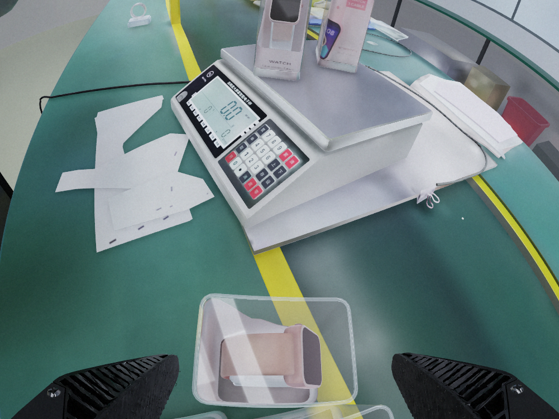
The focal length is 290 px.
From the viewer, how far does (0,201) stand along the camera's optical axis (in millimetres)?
351

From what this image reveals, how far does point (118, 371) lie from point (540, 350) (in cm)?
52.0

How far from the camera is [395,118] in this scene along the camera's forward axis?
34.1cm

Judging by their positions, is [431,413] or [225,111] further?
[225,111]

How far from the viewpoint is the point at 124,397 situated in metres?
0.064

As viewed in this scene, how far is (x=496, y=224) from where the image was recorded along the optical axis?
1.370 ft

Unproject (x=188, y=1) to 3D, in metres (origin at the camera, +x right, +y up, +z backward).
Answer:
(-0.472, 1.073, -1.155)

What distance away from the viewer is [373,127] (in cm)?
31.8

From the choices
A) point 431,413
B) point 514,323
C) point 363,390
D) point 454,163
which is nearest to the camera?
point 431,413

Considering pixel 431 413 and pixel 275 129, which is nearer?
pixel 431 413

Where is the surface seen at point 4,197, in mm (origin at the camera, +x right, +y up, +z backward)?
(-518, 21, -362)

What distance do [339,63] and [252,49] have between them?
5.90 inches

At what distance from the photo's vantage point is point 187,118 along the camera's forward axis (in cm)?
41.1

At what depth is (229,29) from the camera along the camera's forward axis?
33.12 inches

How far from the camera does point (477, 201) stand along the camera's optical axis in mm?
447

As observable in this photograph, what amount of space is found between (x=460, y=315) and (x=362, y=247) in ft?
0.548

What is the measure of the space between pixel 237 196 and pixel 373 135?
0.179 meters

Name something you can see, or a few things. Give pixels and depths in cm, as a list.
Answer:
- boxed watch (319, 342): 14.4 cm
- white card (192, 190): 36.2 cm
- weighing scale (336, 123): 31.0 cm
